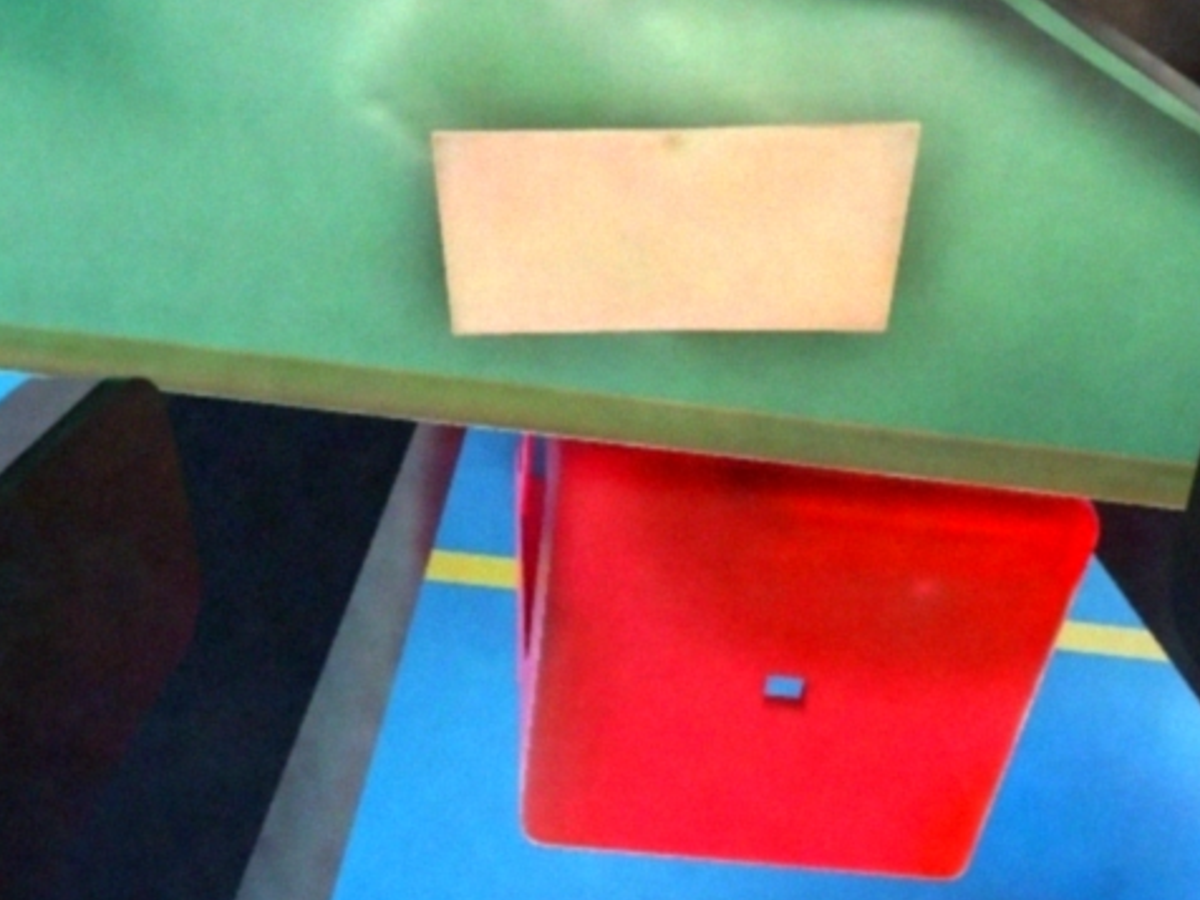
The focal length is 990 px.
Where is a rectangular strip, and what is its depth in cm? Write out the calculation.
Location: (596, 205)
Edges: (441, 230), (904, 225)
Size in pixels = √((904 − 441)² + (230 − 225)²) = 463 px
True size ≈ 5.1 cm
Depth = focal length × true size ÷ size in pixels = 990 × 5.1 ÷ 463 = 10.9 cm
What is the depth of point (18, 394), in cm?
6.2
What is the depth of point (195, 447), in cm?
44.8
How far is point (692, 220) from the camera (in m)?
0.109
